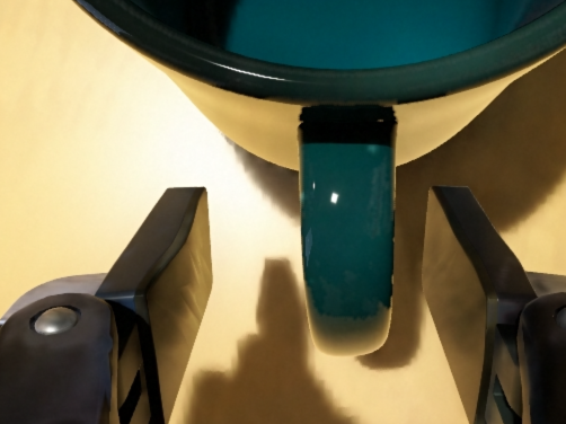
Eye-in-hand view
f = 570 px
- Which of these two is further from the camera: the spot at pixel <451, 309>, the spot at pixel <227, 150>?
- Farther: the spot at pixel <227, 150>
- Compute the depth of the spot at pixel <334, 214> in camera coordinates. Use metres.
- 0.080 meters, roughly.
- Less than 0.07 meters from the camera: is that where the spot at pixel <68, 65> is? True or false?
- false
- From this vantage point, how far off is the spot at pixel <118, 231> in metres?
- 0.166 meters or so.
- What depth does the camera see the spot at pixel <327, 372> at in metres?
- Looks like 0.158 meters.
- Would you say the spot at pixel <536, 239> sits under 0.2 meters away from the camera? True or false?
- true
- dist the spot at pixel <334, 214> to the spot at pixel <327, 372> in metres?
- I'd say 0.089 meters.
